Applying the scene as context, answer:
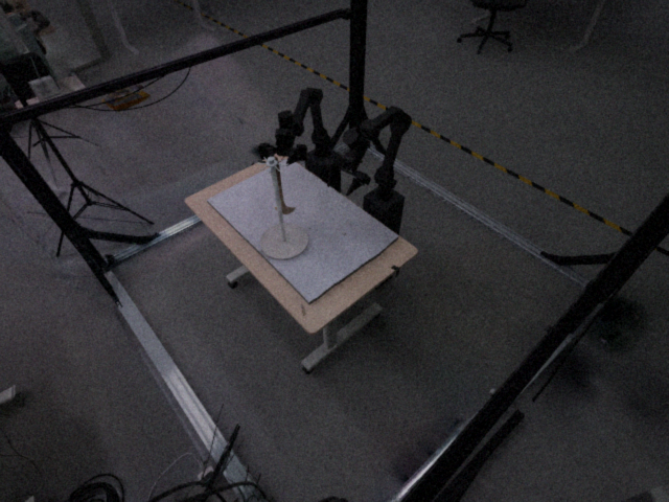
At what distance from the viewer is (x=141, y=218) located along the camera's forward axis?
2.620 metres

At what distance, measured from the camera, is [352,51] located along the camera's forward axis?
2722 mm

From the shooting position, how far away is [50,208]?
199.6 cm

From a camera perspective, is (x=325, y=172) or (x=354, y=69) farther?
(x=354, y=69)

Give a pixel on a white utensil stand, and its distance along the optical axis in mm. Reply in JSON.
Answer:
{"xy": [289, 236], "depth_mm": 1681}

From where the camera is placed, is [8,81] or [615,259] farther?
[8,81]

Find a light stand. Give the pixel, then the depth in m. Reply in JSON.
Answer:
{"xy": [43, 133], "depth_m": 2.136}

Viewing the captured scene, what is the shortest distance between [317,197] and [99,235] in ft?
4.541

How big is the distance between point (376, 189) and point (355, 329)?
0.724m

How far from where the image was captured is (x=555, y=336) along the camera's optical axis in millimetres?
967

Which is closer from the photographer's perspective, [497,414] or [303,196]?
[497,414]

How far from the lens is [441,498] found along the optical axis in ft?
5.117

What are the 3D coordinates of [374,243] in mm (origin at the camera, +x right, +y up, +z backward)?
(173, 34, -1666)

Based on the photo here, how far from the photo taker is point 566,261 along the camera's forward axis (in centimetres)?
228.7

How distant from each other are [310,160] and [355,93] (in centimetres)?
113.2

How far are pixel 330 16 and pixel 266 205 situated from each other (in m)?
1.494

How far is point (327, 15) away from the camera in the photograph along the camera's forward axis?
2487 mm

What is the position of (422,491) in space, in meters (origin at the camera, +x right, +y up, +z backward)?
(0.171, -0.464, -0.750)

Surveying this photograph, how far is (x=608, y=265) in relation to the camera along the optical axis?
1.096 meters
